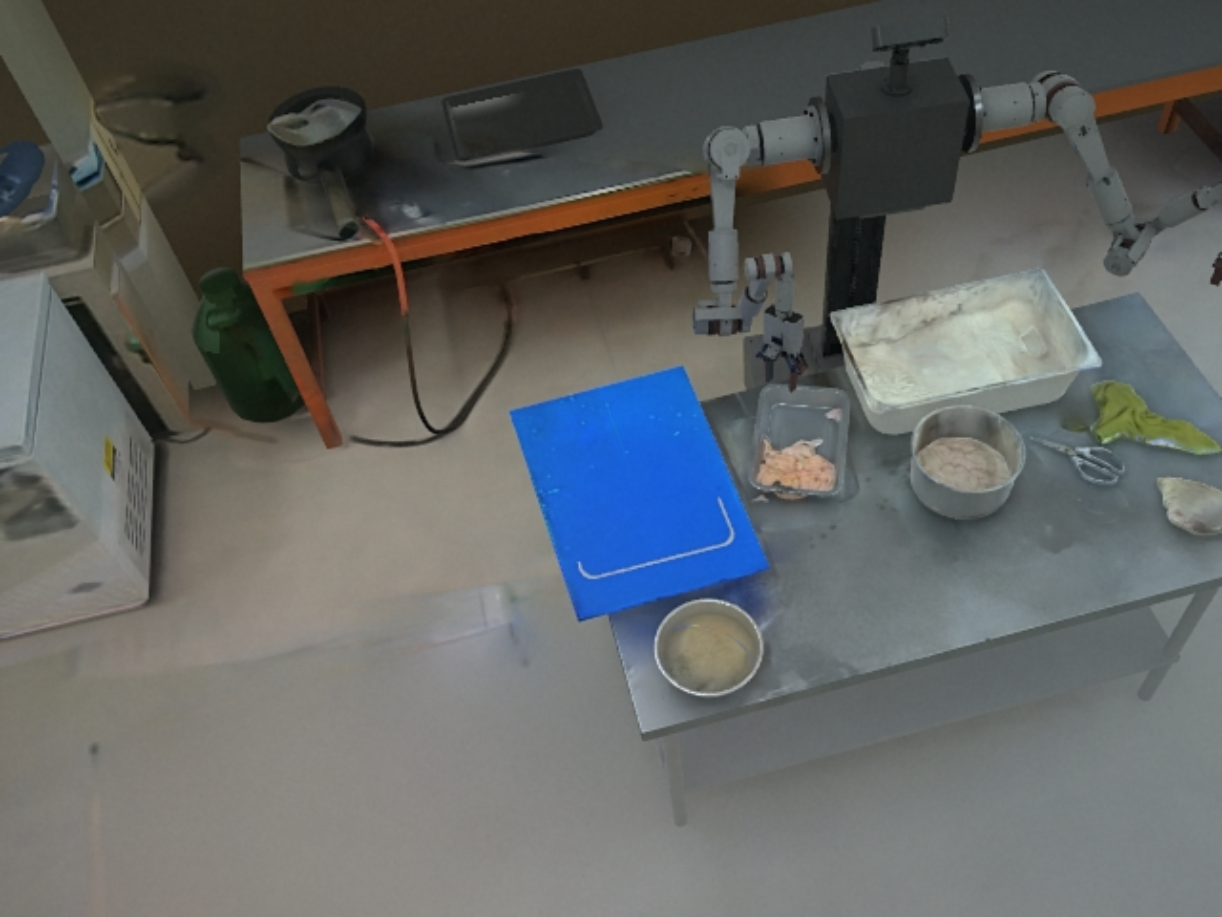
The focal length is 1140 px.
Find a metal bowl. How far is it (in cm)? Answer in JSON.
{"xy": [703, 656], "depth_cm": 231.3}
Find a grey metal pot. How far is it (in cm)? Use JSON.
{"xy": [927, 432], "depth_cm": 255.9}
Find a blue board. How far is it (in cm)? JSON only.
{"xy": [636, 463], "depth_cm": 255.4}
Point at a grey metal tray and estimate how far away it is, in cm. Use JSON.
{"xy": [787, 425], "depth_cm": 270.4}
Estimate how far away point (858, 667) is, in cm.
231.0
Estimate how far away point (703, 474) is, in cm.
252.0
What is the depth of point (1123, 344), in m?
2.76
